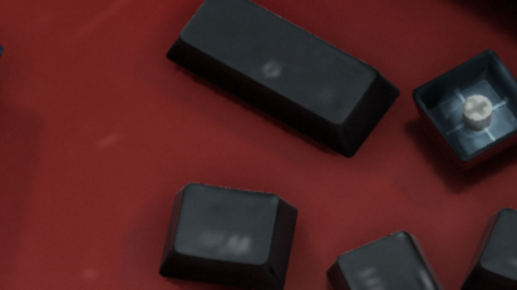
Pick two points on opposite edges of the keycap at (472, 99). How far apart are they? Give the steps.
Physical size ≈ 1.8 cm
Endpoints: (454, 67), (500, 151)
Size in the image = sqrt((500 - 454)^2 + (151 - 67)^2) = 96 px
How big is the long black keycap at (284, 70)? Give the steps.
Physical size ≈ 4.0 cm
Endpoints: (190, 18), (378, 122)
Size in the image = sqrt((378 - 190)^2 + (122 - 18)^2) = 215 px
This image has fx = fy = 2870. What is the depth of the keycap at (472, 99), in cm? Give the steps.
Depth = focal length * physical size / size in the image = 2870 * 1.8 / 96 = 53.8 cm
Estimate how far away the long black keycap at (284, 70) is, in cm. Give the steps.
Depth = focal length * physical size / size in the image = 2870 * 4.0 / 215 = 53.4 cm
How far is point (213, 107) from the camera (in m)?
0.536
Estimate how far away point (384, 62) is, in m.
0.541
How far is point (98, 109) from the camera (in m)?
0.536
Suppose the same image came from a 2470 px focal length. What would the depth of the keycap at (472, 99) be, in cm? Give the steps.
Depth = focal length * physical size / size in the image = 2470 * 1.8 / 96 = 46.3 cm
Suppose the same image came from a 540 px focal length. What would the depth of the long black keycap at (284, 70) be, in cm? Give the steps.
Depth = focal length * physical size / size in the image = 540 * 4.0 / 215 = 10.0 cm
